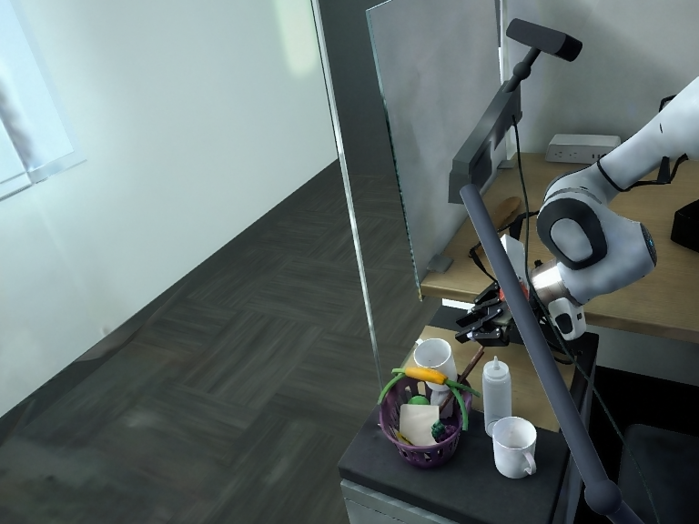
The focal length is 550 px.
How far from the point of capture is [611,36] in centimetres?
142.9

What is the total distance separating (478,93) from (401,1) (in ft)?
1.530

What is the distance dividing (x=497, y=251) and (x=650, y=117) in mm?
1097

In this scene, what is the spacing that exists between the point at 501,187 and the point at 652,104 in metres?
0.449

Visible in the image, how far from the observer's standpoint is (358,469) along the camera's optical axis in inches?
41.45

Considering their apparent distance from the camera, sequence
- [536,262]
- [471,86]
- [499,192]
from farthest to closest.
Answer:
[499,192], [471,86], [536,262]

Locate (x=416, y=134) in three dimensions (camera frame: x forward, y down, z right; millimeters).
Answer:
(1104, -255, 133)

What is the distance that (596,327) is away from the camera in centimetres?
189.4

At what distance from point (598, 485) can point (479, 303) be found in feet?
1.675

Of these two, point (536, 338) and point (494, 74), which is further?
point (494, 74)

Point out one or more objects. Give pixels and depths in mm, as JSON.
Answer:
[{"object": "white mug", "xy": [511, 436], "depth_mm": 1020}, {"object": "brown wooden utensil", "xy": [502, 208], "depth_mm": 1362}, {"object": "clear squeeze bottle", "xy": [501, 394], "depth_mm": 997}, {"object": "purple basket", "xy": [387, 395], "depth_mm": 1081}, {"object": "white cup", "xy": [432, 353], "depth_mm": 1109}]

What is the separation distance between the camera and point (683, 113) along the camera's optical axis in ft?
2.316

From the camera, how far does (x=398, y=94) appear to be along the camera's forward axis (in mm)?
1024

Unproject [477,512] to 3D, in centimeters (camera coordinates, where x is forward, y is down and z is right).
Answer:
(94.1, 42.6, 21.7)

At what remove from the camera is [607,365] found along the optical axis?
1953 mm

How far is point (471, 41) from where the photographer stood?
135.0cm

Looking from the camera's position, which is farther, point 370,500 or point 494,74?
point 494,74

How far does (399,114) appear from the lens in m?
1.032
